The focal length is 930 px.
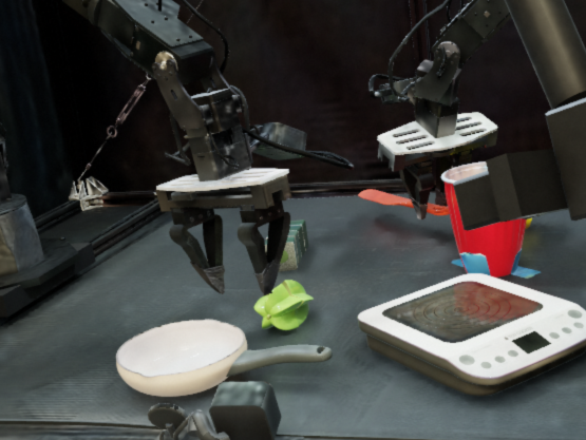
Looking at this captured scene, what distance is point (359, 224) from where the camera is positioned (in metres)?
1.29

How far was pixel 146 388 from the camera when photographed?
0.82 metres

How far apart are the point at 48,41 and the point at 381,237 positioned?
666mm

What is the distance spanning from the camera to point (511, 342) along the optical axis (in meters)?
0.77

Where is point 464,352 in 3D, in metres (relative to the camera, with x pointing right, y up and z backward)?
(0.142, -0.110, -0.760)

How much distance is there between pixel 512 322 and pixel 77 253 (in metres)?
0.59

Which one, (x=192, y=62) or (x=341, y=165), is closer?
(x=192, y=62)

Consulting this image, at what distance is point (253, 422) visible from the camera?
71.4 centimetres

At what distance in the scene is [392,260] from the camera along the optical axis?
1.12 m

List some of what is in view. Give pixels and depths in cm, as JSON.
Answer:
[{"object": "pan", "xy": [224, 354], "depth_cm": 89.7}, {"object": "green starfruit", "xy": [273, 309], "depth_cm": 93.1}, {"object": "white stove", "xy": [447, 322], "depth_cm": 82.5}]

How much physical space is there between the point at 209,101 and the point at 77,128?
0.77 m

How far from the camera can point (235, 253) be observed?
123.4 centimetres

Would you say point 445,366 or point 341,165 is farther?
point 341,165

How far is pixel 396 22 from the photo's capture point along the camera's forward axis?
1362mm

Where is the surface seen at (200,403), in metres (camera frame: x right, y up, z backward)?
(-0.080, -0.161, -0.820)

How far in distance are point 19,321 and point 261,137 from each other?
0.38 m

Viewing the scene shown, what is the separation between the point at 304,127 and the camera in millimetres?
1458
